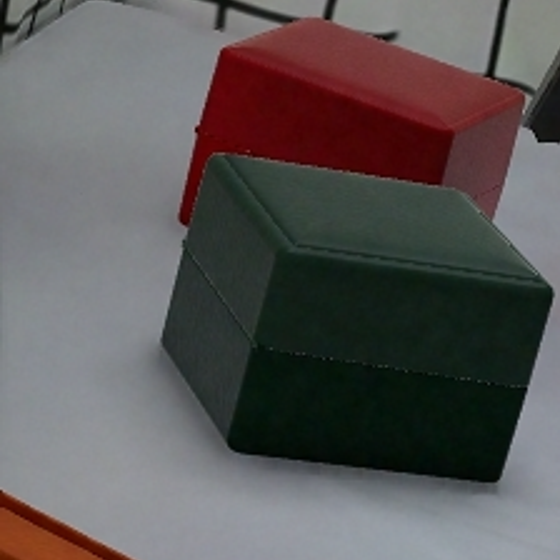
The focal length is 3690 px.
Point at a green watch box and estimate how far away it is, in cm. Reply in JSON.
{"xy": [291, 316], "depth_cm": 128.1}
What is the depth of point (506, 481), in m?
1.349
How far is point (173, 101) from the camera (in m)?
1.689
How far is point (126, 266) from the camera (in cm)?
145.6
